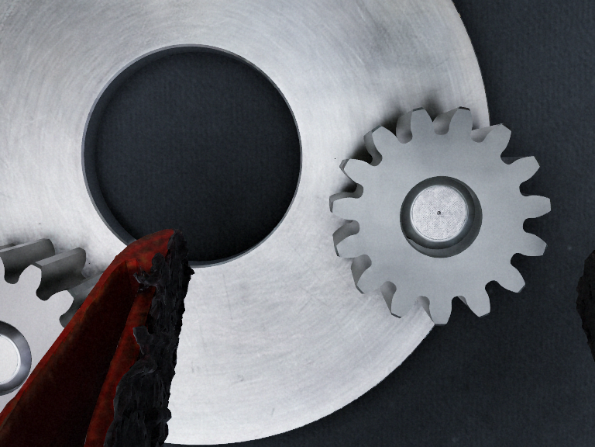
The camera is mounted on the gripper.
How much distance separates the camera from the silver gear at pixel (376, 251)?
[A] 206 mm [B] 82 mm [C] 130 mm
C
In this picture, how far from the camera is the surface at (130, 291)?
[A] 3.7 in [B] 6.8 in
A
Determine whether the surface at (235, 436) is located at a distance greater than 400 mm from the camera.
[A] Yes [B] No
B
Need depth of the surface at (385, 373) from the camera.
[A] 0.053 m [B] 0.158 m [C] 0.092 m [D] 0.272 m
B
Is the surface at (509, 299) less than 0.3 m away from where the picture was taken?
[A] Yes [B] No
A
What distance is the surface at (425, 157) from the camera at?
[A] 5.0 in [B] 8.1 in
A
